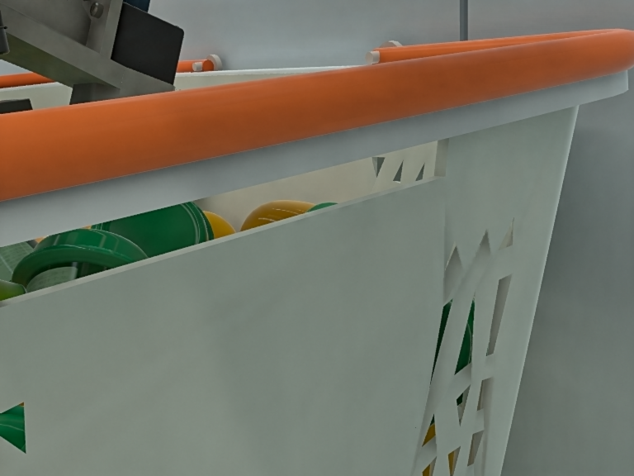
pixel x=111, y=11 z-depth (mm) = 243
depth at pixel x=529, y=73 (mm) = 165
distance camera to pixel x=143, y=311 (mm) = 134
closest to lens, pixel x=447, y=178 or pixel x=270, y=57 = pixel x=447, y=178
